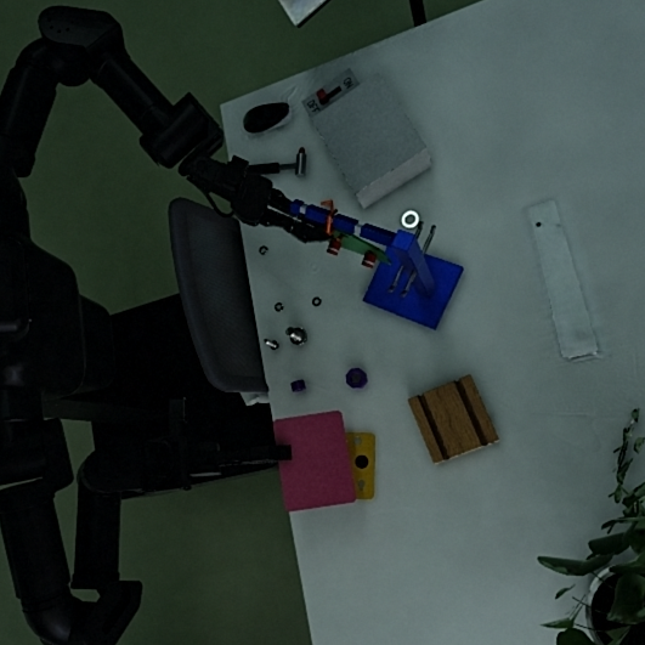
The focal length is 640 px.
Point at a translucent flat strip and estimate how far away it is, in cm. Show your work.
Location: (550, 241)
Edge pixels: (537, 204), (580, 355)
Span in the image = √((580 − 537)² + (355 − 204)²) = 157 px
Physical span ≈ 29.7 cm
Depth = focal length × physical span ÷ span in the image = 640 × 29.7 ÷ 157 = 121.1 cm
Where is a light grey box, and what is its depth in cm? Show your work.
Location: (362, 129)
Edge pixels: (331, 154), (402, 109)
Span in the image = √((402 − 331)² + (154 − 109)²) = 84 px
Physical span ≈ 15.6 cm
Depth = focal length × physical span ÷ span in the image = 640 × 15.6 ÷ 84 = 118.9 cm
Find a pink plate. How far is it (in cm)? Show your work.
Location: (313, 486)
Edge pixels: (307, 414), (321, 507)
Span in the image = √((321 − 307)² + (507 − 414)²) = 94 px
Physical span ≈ 17.1 cm
Depth = focal length × physical span ÷ span in the image = 640 × 17.1 ÷ 94 = 116.4 cm
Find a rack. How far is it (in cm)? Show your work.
Location: (462, 411)
Edge pixels: (440, 386), (466, 453)
Span in the image = √((466 − 440)² + (453 − 386)²) = 72 px
Physical span ≈ 13.1 cm
Depth = focal length × physical span ÷ span in the image = 640 × 13.1 ÷ 72 = 116.4 cm
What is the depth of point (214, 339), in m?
1.28
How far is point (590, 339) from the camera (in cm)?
114.1
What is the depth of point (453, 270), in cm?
122.4
